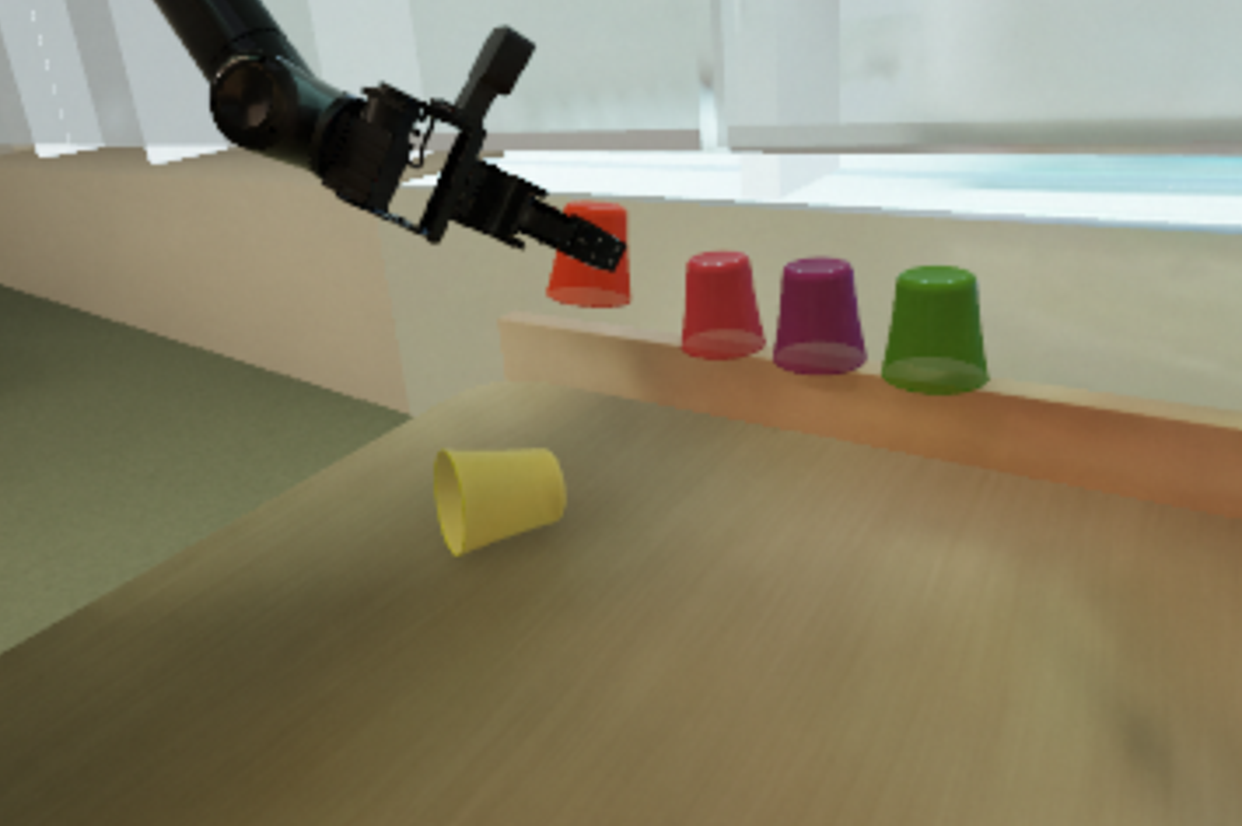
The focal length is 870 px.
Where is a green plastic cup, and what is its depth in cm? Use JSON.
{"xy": [935, 348], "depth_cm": 64.7}
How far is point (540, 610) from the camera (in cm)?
56.6
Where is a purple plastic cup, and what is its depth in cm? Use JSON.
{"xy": [820, 344], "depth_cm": 70.7}
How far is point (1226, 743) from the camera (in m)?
0.413
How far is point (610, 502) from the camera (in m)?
0.680
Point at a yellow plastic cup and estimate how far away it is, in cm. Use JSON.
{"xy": [495, 505], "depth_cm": 61.0}
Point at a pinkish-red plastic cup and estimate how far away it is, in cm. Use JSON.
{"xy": [729, 292], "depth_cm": 75.6}
